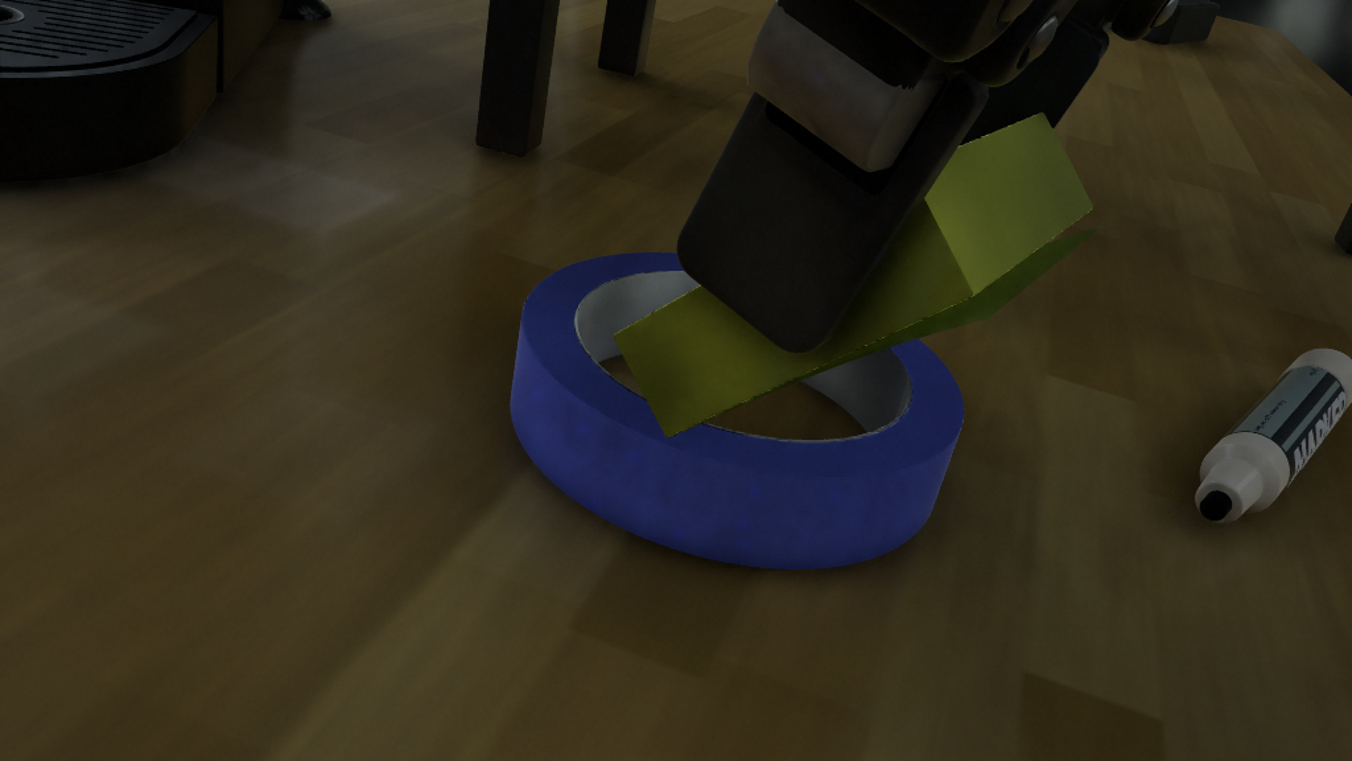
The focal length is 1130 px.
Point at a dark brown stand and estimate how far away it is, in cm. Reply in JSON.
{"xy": [526, 48], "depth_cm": 38.9}
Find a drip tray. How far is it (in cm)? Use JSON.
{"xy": [81, 138], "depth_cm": 31.3}
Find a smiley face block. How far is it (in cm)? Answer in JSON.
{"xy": [681, 375], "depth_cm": 14.9}
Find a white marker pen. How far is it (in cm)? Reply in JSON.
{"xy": [1303, 394], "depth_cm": 30.0}
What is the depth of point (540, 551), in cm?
21.3
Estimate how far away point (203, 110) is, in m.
0.38
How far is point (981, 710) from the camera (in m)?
0.20
